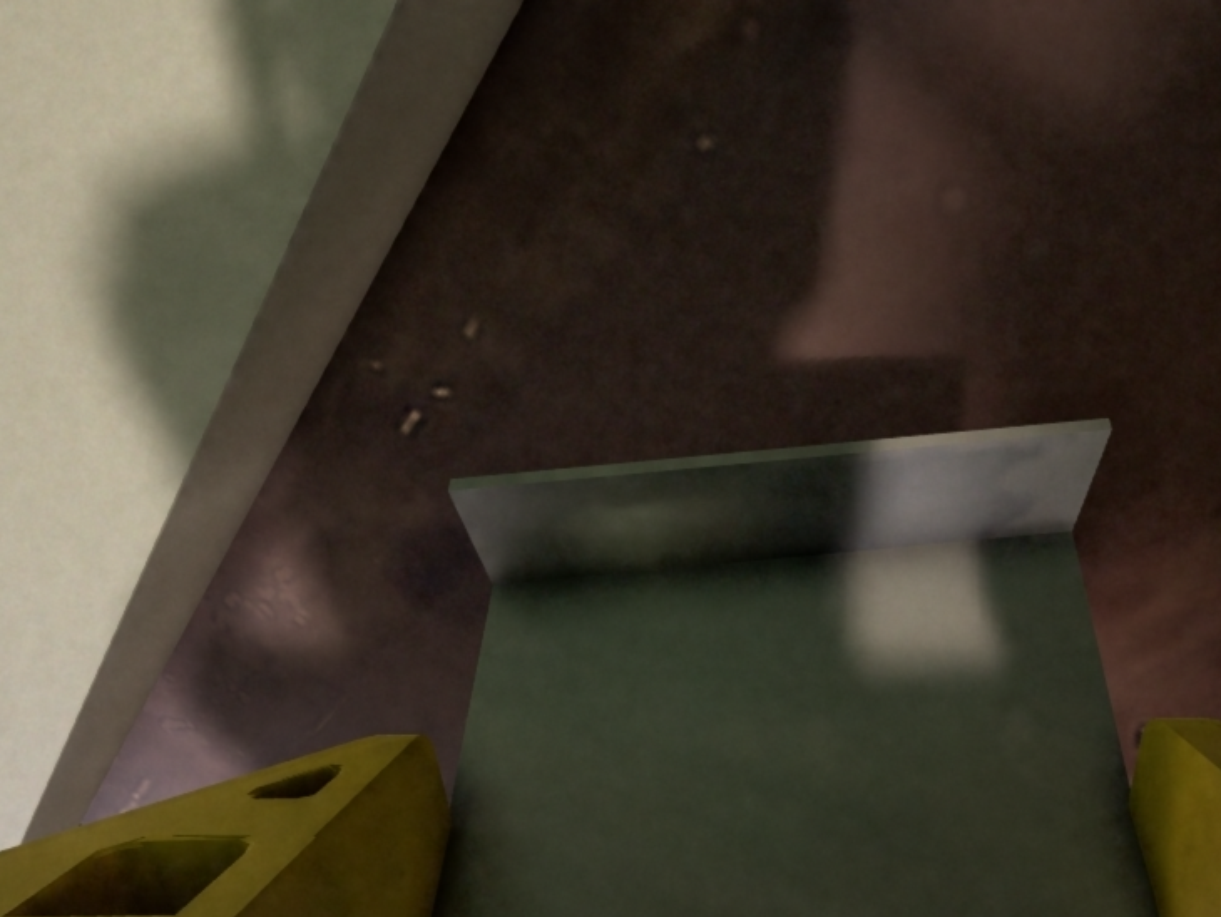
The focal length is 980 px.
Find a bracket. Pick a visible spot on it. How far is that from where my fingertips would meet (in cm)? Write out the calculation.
Where the fingertips would meet: at (785, 771), depth ≈ 9.5 cm
Bracket: at (766, 765), depth ≈ 10.0 cm
Forward = object depth − fingertip depth = 10.0 − 9.5 = 0.5 cm
Right of the fingertips ≈ -0.2 cm
Down from the fingertips ≈ 0.1 cm
Distance = √(forward² + right² + down²) = √(0.5² + (-0.2)² + 0.1²) = 0.5 cm
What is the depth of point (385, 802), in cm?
8.3
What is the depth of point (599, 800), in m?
0.10
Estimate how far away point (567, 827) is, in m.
0.10
